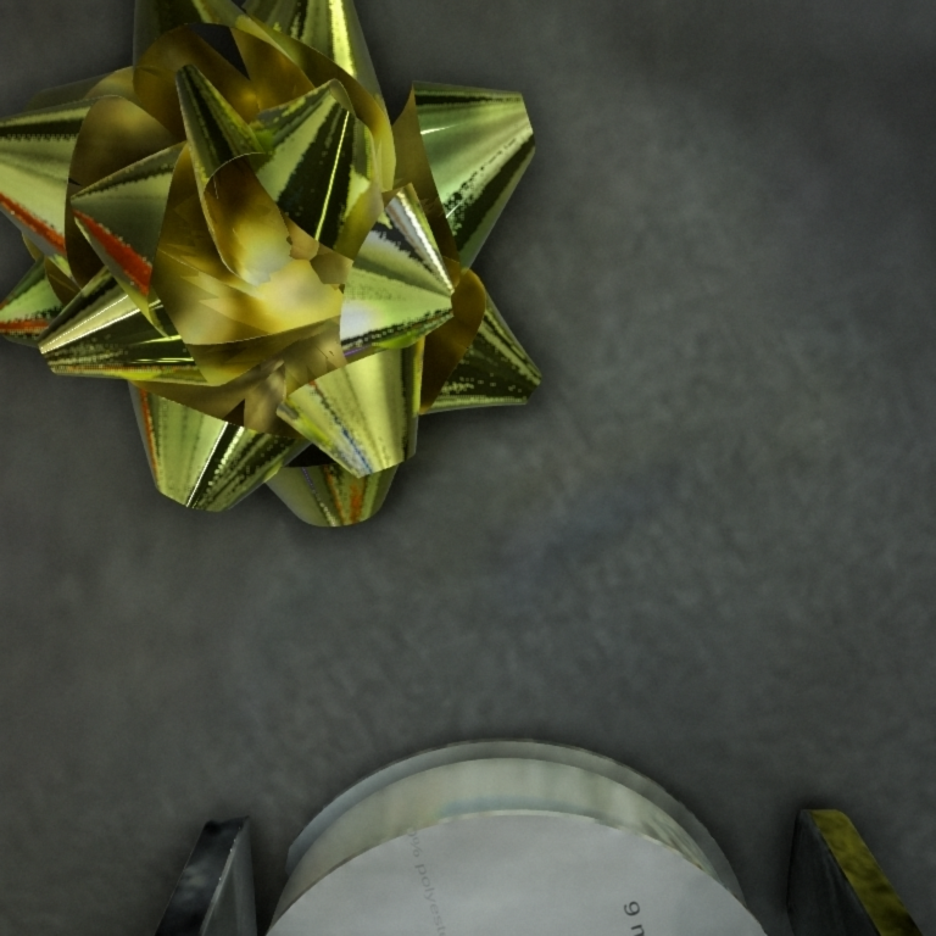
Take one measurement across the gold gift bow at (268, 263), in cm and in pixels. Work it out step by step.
Actual span ≈ 5.5 cm
Opposite edges: (34, 263), (471, 263)
Span in pixels = 471 − 34 = 437 px
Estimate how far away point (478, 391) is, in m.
0.096
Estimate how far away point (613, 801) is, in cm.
11.4
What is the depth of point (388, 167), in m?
0.094
